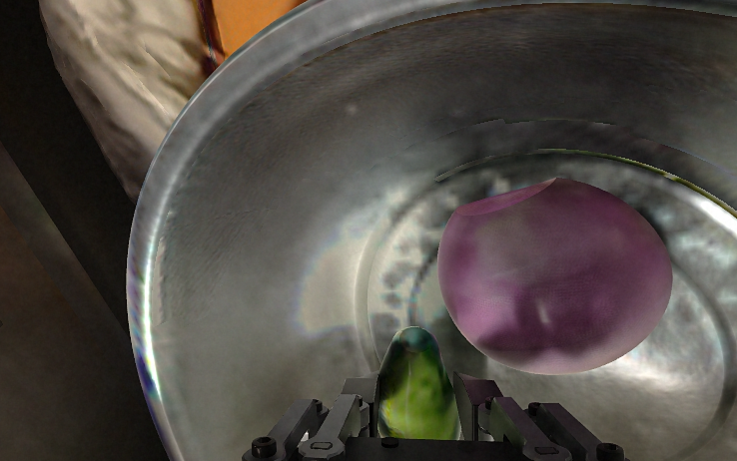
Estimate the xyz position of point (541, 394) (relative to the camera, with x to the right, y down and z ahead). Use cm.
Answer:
(8.3, 7.9, 24.2)

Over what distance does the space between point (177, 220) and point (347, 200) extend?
0.078 metres

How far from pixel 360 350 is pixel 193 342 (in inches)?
3.65

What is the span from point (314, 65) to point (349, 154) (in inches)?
2.97

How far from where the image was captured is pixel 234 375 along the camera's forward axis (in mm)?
254

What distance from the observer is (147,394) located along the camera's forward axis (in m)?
0.227

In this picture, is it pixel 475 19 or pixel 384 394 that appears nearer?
pixel 475 19

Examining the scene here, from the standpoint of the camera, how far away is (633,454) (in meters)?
0.231

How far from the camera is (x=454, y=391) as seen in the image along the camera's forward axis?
22.0 centimetres

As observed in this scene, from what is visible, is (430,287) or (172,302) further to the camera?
(430,287)

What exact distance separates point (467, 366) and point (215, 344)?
0.411 ft

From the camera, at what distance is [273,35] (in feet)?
0.414

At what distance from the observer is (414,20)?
0.112 meters

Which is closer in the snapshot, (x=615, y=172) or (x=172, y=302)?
(x=615, y=172)

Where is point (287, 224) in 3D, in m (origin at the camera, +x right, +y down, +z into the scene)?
(-0.037, -0.003, 0.230)

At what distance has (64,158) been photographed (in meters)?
0.318

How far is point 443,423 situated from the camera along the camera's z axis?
0.699 feet
